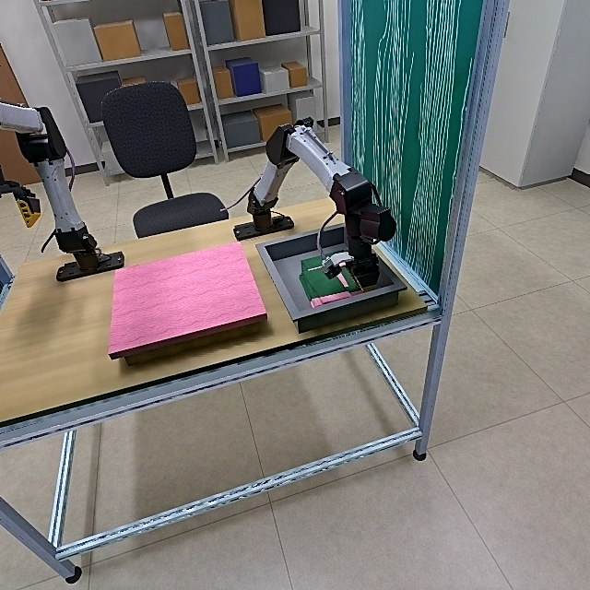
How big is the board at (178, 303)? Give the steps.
Physical span: about 36.0 cm
Edges: (110, 321), (255, 283)
Span in the image = sqrt((255 - 110)^2 + (321 - 283)^2) = 150 px
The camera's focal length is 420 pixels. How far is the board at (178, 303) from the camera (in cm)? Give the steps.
Depth = focal length * physical span / span in the image = 420 * 36.0 / 150 = 100.8 cm
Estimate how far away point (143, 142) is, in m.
2.157
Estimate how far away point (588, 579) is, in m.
1.214
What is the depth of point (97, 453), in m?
1.684
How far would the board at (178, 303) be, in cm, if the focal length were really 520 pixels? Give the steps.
Depth = focal length * physical span / span in the image = 520 * 36.0 / 150 = 124.8 cm
